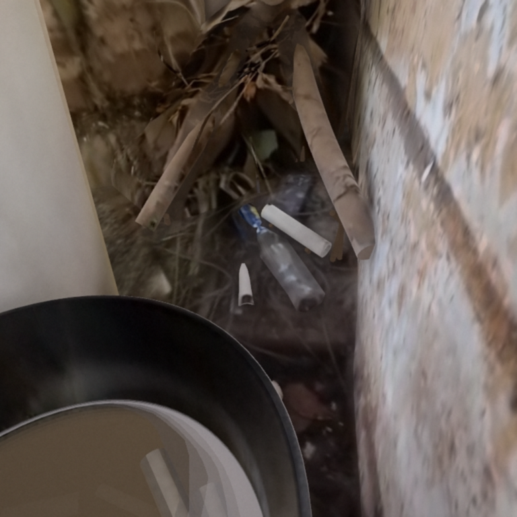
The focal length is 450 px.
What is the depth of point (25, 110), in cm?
21.9
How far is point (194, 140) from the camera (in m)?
0.478
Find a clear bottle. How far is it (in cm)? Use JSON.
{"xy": [294, 269], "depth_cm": 44.8}
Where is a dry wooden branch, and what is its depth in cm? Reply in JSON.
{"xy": [354, 226], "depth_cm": 38.9}
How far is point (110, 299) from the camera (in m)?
0.241
